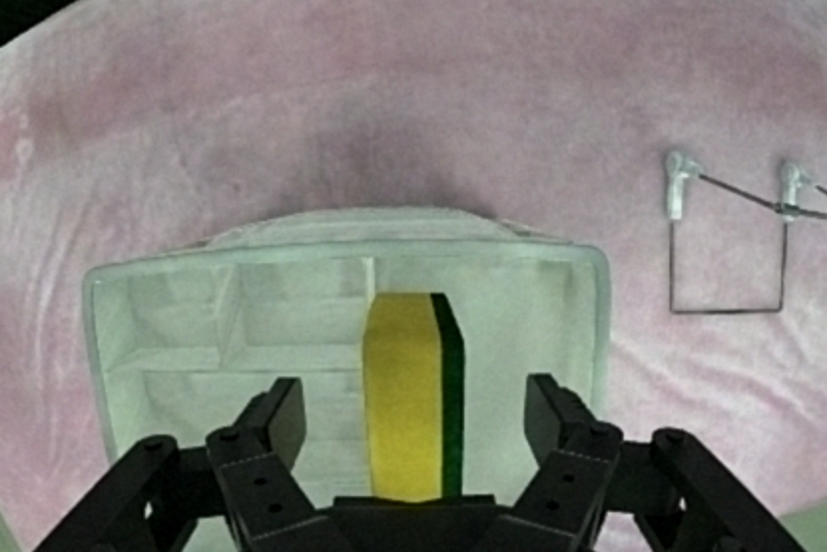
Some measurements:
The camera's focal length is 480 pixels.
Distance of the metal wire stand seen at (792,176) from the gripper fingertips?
About 44.7 cm.

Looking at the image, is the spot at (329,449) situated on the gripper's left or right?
Left.

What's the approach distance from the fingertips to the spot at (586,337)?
About 2.7 cm.

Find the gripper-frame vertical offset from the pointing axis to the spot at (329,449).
4.2 cm down.

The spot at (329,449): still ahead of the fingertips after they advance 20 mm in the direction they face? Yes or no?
Yes.

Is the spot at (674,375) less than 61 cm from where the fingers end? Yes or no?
Yes.

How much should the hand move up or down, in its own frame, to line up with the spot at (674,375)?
9.5 cm down.

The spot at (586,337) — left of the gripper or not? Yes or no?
No.

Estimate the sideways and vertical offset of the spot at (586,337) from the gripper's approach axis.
6.6 cm right, 1.4 cm up.

